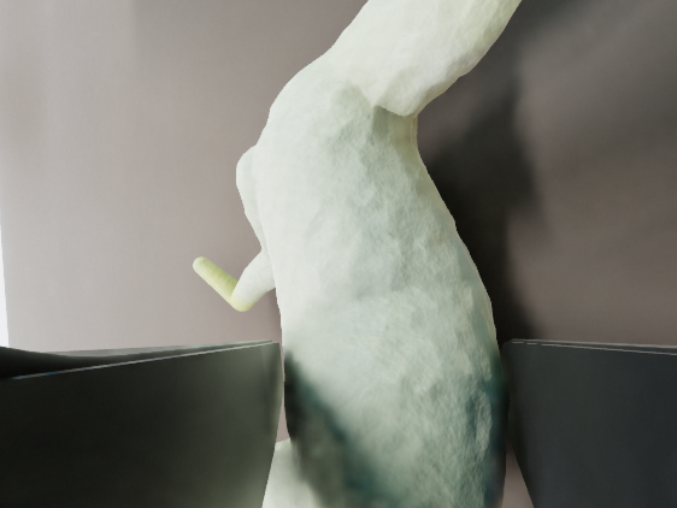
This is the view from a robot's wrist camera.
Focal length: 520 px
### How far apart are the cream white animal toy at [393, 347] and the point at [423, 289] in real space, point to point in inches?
0.4 inches or so.

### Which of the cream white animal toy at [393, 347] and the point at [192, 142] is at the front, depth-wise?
The cream white animal toy at [393, 347] is the nearer one.

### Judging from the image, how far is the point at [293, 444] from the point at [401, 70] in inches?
~2.5 inches

